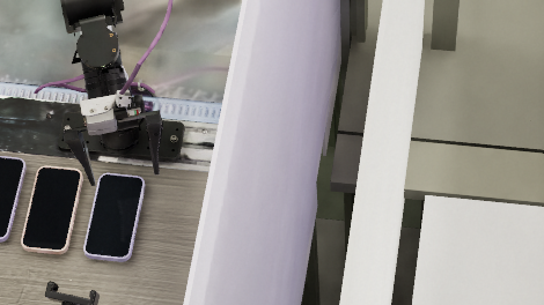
Euclidean distance the pink phone located at (49, 199) to the lavender phone located at (115, 223):
0.4 ft.
